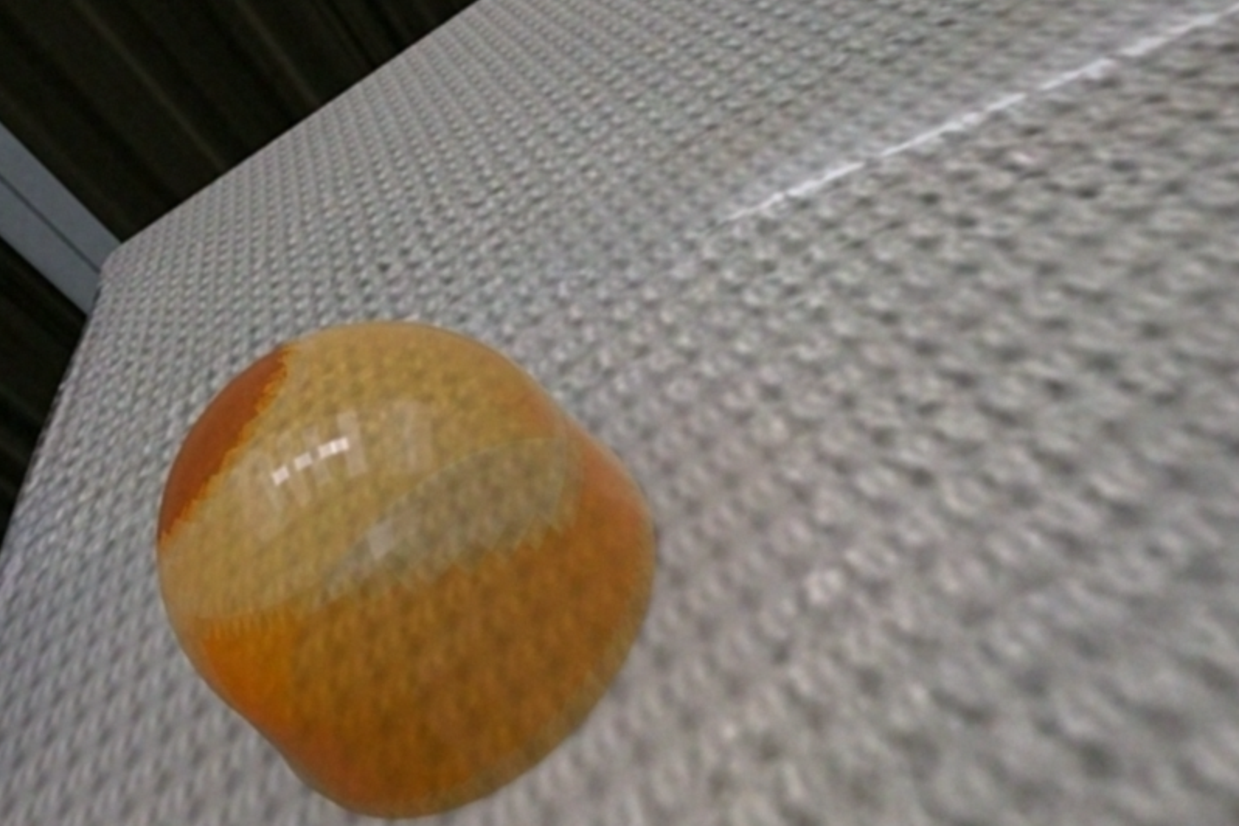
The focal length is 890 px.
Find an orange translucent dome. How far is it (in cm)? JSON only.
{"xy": [401, 606], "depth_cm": 11.8}
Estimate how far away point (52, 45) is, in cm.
70.0
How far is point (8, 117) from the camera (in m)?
0.680
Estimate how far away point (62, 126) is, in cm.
70.9
